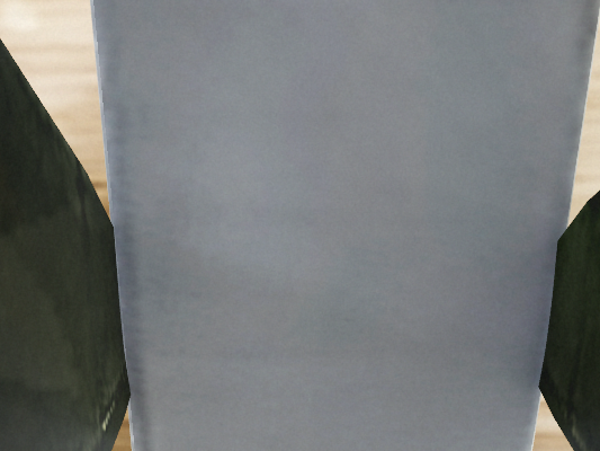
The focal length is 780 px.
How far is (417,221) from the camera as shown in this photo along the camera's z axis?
88 millimetres

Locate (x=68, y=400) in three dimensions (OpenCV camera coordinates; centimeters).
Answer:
(-2.1, 1.6, 7.1)

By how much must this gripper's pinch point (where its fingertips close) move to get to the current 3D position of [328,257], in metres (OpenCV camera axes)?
(0.000, 0.000, -0.011)

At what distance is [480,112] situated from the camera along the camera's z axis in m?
0.08

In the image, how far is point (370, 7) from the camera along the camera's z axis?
0.08 m

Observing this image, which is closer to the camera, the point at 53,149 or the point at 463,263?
the point at 53,149

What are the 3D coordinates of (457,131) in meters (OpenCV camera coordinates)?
(0.017, -0.010, 0.084)

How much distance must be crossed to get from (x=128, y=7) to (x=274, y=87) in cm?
1.6

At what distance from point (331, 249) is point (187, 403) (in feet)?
0.09

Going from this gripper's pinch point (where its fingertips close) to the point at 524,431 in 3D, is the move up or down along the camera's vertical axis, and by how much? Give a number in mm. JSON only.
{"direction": "down", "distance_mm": 22}

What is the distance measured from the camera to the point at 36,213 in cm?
6.2

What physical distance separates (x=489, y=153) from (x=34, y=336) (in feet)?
0.17

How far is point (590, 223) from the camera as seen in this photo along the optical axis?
0.263 feet

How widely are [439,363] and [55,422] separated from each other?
0.155ft

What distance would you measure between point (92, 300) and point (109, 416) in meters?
0.01

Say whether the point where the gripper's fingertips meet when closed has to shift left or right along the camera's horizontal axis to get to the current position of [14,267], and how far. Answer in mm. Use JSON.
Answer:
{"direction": "left", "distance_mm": 25}

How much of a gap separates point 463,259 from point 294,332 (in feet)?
0.07

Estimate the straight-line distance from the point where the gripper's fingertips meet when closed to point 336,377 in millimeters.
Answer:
15

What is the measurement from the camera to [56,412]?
0.222 feet

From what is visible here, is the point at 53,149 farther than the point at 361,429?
No

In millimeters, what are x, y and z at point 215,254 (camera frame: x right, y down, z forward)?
(-10, 3, 88)

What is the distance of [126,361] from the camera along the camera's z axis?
0.09 meters

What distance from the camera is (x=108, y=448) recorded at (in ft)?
0.28

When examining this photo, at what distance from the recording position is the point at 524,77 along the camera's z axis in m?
0.08
